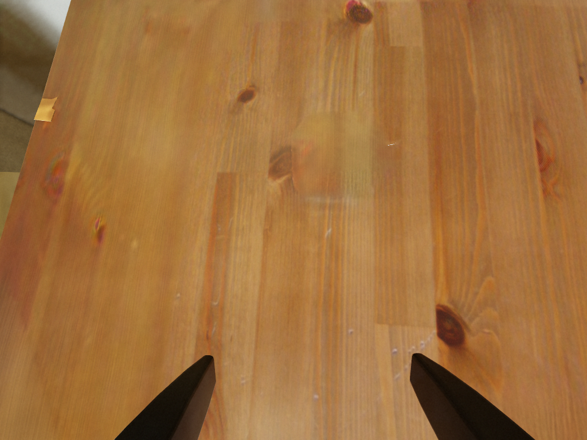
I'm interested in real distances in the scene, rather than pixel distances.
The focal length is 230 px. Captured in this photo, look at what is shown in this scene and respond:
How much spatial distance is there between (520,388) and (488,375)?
0.023m

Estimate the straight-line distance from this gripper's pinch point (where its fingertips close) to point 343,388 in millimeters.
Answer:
107

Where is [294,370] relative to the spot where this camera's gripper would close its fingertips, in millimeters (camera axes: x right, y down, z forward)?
(-7, 54, 83)

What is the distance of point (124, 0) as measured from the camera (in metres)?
0.248

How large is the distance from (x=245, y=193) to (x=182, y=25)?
0.649ft

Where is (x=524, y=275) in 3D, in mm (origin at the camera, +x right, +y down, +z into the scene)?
(181, 43, 179)

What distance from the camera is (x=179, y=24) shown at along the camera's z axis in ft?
0.783

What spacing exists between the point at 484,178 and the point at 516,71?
0.372ft

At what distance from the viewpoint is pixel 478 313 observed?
0.175m

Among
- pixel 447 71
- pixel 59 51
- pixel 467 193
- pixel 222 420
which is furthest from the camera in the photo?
pixel 59 51

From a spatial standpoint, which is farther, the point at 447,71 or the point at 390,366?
the point at 447,71

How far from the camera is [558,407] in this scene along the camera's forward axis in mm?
162

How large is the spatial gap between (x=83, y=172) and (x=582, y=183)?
1.431 feet

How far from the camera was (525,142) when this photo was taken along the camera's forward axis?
0.199 metres

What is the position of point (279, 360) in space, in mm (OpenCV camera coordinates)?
(-11, 107, 175)

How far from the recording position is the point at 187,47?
0.233 metres

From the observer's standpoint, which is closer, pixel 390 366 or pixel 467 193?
pixel 390 366

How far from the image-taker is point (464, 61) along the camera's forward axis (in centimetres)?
21.6

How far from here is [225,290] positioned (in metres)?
0.186

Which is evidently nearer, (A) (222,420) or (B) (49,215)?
(A) (222,420)

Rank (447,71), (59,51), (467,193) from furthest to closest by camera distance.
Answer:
(59,51)
(447,71)
(467,193)

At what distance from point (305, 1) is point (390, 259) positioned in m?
0.273

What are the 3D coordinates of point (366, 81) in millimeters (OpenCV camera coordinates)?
(69, -131, 217)

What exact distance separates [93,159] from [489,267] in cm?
35.6

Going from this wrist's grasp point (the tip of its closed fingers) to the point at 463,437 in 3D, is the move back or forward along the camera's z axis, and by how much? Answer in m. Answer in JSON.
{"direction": "back", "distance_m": 0.025}

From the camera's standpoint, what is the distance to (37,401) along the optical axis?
0.176 meters

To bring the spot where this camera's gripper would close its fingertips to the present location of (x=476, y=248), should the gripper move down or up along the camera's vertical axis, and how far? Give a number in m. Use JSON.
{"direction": "up", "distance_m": 0.037}
